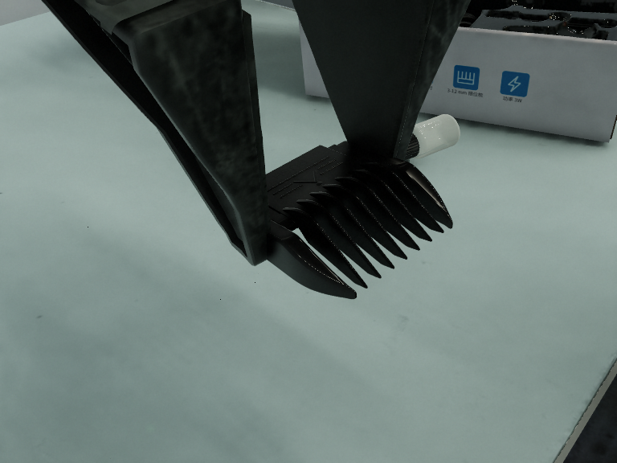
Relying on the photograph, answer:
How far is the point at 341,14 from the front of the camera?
0.159m

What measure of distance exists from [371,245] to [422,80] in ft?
0.152

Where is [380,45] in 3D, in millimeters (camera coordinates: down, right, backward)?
(-49, 19, -153)

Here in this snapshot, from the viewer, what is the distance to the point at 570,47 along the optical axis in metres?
0.330

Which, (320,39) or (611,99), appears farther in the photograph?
(611,99)

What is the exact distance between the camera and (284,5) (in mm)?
412

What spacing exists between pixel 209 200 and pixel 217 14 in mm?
67

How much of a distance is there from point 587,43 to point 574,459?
22.8 centimetres

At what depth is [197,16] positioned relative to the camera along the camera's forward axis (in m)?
0.095

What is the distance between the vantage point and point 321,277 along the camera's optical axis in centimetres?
14.2

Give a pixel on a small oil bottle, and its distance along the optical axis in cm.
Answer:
(435, 128), 34.8 cm

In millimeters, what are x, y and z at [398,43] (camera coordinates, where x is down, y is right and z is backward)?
(-48, 23, -148)

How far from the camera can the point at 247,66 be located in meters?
0.109

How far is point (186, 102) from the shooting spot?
104mm

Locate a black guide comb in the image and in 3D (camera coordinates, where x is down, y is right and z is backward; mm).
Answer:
[350,178], at (-15, 12, -160)

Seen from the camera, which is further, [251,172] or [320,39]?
[320,39]

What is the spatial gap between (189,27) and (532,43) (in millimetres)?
297

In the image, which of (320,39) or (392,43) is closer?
(392,43)

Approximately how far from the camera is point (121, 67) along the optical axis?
0.474 ft
